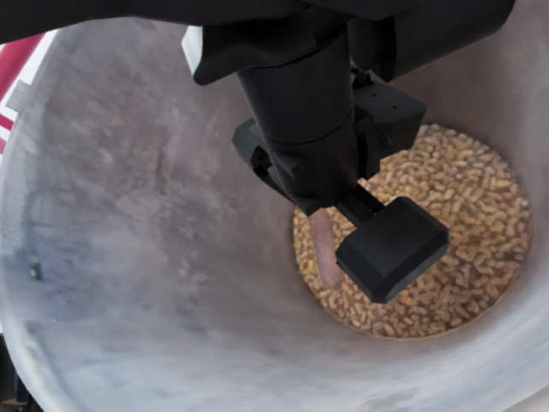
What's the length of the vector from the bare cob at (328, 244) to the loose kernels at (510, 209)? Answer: 7.6 inches
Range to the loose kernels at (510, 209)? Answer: 12.2 inches
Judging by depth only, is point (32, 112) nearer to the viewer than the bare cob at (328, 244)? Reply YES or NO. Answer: YES
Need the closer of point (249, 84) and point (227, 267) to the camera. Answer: point (249, 84)
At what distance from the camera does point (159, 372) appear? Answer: 5.5 inches
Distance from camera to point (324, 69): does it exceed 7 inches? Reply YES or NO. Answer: NO
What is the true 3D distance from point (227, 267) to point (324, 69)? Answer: 8.0 inches
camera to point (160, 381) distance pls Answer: 5.2 inches
